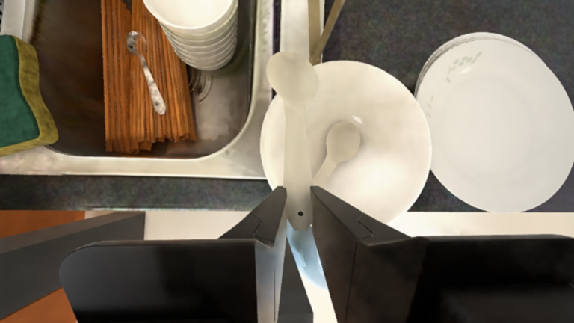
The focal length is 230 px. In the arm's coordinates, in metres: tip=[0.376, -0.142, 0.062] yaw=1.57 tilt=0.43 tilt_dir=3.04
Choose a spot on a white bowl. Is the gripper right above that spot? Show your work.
White bowl: at (224, 41)
Going straight down, the gripper lands at: (281, 187)
Error right in the picture ≈ -0.076 m
Error up in the picture ≈ 0.210 m
Picture right, in the arm's axes = (cos(yaw), sin(yaw)) = (cos(1.57), sin(1.57)) = (0.001, 1.000)
Picture up, in the arm's axes = (-sin(yaw), cos(yaw)) = (-1.000, 0.001)
Move = error right * picture right + error up * picture up = -0.076 * (0.001, 1.000) + 0.210 * (-1.000, 0.001) = (-0.210, -0.076) m
New position = tip + move = (0.376, -0.142) + (-0.210, -0.076) = (0.166, -0.218) m
Distance to move = sqrt((-0.210)^2 + (-0.076)^2) = 0.223 m
Lined up (within 0.02 m)? 0.223 >= 0.02, so no
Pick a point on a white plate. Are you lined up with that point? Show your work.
White plate: at (510, 117)
Going straight down, the gripper lands at: (281, 187)
Error right in the picture ≈ 0.277 m
Error up in the picture ≈ 0.080 m
Picture right, in the arm's axes = (cos(yaw), sin(yaw)) = (cos(1.57), sin(1.57)) = (0.001, 1.000)
Picture up, in the arm's axes = (-sin(yaw), cos(yaw)) = (-1.000, 0.001)
Move = error right * picture right + error up * picture up = 0.277 * (0.001, 1.000) + 0.080 * (-1.000, 0.001) = (-0.080, 0.277) m
New position = tip + move = (0.376, -0.142) + (-0.080, 0.277) = (0.296, 0.135) m
Distance to move = sqrt((-0.080)^2 + 0.277^2) = 0.288 m
Lined up (within 0.02 m)? 0.288 >= 0.02, so no
